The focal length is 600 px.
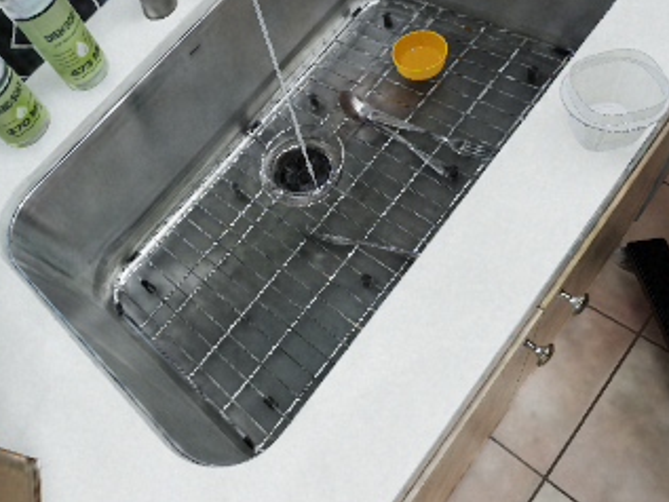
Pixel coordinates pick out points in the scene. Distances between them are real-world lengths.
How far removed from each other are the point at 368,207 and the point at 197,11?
1.125 feet

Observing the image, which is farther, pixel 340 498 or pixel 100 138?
pixel 100 138

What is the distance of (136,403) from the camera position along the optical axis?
552 millimetres

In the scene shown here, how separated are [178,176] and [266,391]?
12.86 inches

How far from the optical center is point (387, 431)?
1.633 ft

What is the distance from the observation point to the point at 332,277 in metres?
0.79

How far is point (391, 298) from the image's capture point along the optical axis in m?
0.54

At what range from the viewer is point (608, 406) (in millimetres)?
1357

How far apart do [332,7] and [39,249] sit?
59.3 cm

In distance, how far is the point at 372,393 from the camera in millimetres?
510

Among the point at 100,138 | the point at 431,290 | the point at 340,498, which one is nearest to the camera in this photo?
the point at 340,498

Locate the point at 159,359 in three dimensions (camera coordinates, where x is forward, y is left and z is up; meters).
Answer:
(0.782, 0.232, -0.140)

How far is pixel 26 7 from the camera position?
1.825 feet

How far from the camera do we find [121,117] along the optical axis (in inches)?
28.26

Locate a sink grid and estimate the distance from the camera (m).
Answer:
(530, 74), 0.869 m

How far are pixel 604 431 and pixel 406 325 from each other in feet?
3.15

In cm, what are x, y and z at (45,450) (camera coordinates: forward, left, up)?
(52.3, 25.7, -17.6)

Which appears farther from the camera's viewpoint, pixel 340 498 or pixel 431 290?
pixel 431 290
